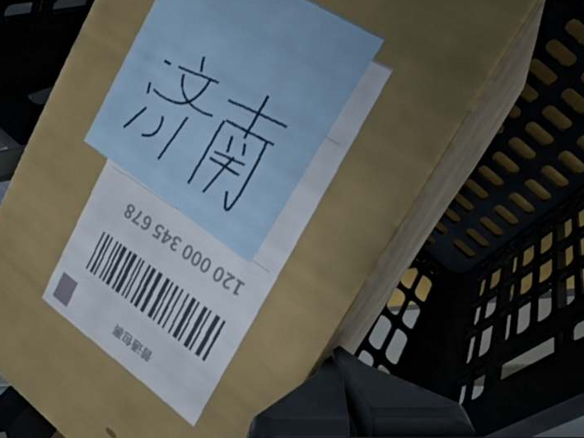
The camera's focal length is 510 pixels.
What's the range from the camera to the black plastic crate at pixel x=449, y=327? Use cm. 48.3 centimeters.
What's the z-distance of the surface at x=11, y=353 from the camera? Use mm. 193 millimeters.
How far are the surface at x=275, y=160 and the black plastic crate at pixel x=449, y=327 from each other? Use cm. 38.2 centimeters.
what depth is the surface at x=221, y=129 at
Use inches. 6.4 inches.
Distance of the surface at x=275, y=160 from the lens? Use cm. 15.5 centimeters.
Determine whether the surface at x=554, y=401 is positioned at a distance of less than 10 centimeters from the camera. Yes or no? No.
